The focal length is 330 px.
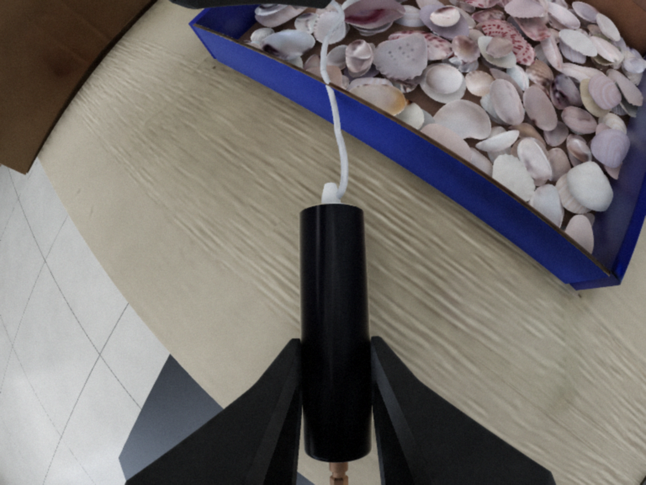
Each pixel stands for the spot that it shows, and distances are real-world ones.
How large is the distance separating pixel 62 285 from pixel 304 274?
1.530 metres

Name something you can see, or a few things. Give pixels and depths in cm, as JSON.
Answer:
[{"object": "light grey seashell", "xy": [400, 61], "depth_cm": 15.9}, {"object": "lilac clam shell", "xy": [615, 151], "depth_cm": 12.3}, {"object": "white clam shell", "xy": [293, 43], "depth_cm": 17.7}]

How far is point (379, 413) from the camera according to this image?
0.294 ft

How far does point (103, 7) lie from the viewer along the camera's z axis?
0.201m

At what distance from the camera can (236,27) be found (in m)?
0.191

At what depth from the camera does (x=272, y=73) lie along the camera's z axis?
0.161m

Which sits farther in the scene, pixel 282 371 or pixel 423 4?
pixel 423 4

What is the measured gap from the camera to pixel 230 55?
0.175m

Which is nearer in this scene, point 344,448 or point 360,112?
point 344,448

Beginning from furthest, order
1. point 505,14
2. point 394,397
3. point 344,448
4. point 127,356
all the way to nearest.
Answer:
point 127,356, point 505,14, point 344,448, point 394,397

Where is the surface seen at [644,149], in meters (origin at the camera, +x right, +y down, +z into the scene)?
(0.165, -0.048, 0.105)

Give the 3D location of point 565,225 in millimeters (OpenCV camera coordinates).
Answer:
(125, -9, 137)

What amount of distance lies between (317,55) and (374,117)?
81 millimetres

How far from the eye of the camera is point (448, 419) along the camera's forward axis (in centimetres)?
5.4

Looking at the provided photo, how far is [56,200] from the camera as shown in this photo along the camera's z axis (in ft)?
3.999

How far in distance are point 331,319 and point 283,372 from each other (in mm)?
25

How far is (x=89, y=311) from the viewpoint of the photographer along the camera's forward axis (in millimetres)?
1057

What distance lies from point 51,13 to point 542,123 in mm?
378
